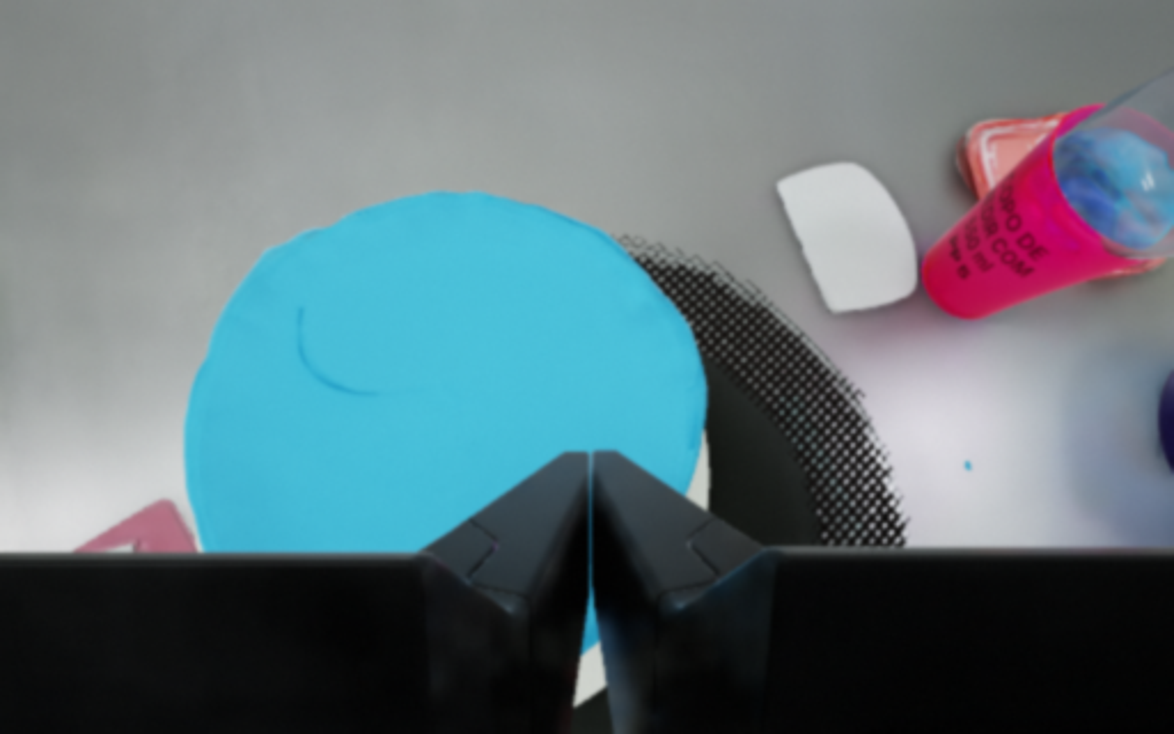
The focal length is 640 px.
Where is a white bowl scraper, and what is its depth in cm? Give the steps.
Pixel: (831, 232)
Edge pixels: (824, 165), (882, 304)
Size in pixels = √((882 − 824)² + (304 − 165)²) = 151 px
Real size ≈ 10.9 cm
Distance from the camera = focal length × real size ÷ size in pixels = 640 × 10.9 ÷ 151 = 46.2 cm
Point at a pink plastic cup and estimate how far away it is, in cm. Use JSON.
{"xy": [1010, 223], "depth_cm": 36.1}
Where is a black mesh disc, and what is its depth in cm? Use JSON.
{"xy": [753, 432], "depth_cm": 29.7}
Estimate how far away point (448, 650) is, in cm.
3.1
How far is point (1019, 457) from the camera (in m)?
0.420
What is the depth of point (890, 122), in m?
0.485
